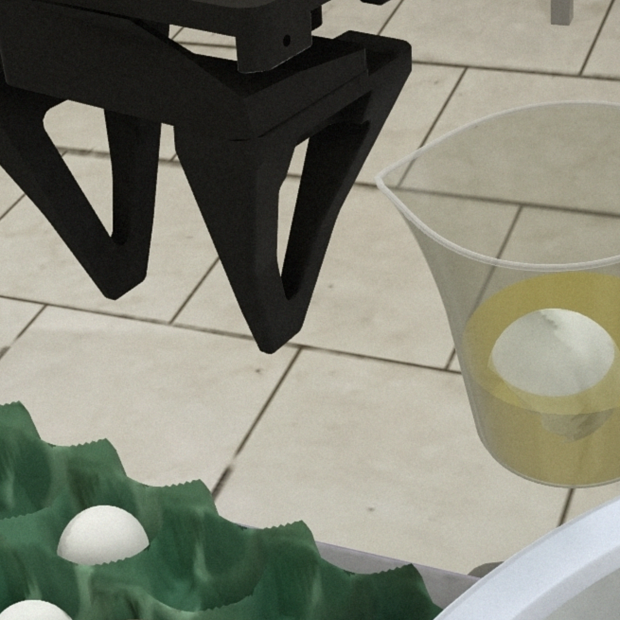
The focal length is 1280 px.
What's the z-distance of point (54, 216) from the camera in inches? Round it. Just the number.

13

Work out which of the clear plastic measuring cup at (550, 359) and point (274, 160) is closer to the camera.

point (274, 160)

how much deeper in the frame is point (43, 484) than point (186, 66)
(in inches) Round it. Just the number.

13

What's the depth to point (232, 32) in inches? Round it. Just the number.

10

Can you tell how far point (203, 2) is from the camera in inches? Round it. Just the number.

10

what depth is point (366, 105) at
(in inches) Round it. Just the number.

12

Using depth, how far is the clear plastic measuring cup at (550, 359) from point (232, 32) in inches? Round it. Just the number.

8

